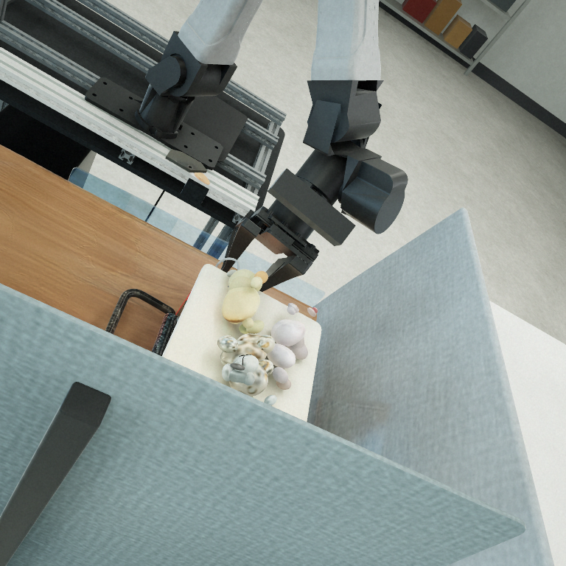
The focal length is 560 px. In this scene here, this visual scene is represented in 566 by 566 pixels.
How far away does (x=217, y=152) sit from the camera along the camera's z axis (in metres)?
0.84

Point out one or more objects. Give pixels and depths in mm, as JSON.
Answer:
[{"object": "spotted plush toy", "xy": [240, 352], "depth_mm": 504}, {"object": "pale pink plush toy", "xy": [283, 335], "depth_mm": 549}, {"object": "pale yellow plush toy", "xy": [243, 304], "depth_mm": 536}]

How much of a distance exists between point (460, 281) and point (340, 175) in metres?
0.18

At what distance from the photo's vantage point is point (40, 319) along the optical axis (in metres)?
0.25

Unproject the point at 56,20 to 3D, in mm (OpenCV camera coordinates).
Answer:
(-371, -431, 921)

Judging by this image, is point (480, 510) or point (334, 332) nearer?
point (480, 510)

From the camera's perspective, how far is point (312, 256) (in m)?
0.61

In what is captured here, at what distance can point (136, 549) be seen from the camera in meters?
0.41

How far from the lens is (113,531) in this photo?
399mm

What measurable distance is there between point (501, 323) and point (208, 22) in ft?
2.10

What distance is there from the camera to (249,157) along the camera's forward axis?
3.170 ft

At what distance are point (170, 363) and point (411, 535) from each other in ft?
0.63

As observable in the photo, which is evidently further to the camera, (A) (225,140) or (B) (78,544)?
(A) (225,140)

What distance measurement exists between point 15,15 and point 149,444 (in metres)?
0.83

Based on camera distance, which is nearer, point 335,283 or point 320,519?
point 320,519

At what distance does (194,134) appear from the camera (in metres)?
0.84

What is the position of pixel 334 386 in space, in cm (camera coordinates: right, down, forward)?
(6.5, 13.2, 71.5)

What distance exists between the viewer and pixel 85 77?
2.630 feet
